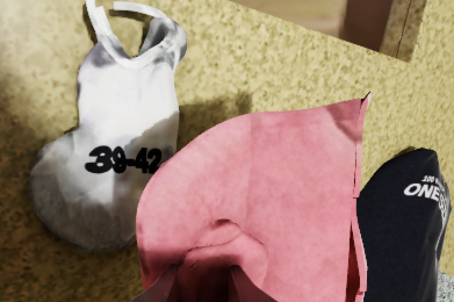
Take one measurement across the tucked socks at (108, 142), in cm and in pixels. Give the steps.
Physical span ≈ 14.9 cm
Edges: (75, 247), (152, 7)
Apparent span = sqrt((152 - 75)^2 + (247 - 7)^2) = 252 px
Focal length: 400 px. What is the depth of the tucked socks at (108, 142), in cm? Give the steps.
Distance from the camera = focal length * physical span / apparent span = 400 * 14.9 / 252 = 23.7 cm
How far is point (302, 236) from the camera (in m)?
0.155
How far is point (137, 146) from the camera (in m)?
0.234
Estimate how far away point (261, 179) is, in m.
0.159
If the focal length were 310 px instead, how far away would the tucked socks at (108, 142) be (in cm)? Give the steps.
Distance from the camera = focal length * physical span / apparent span = 310 * 14.9 / 252 = 18.3 cm
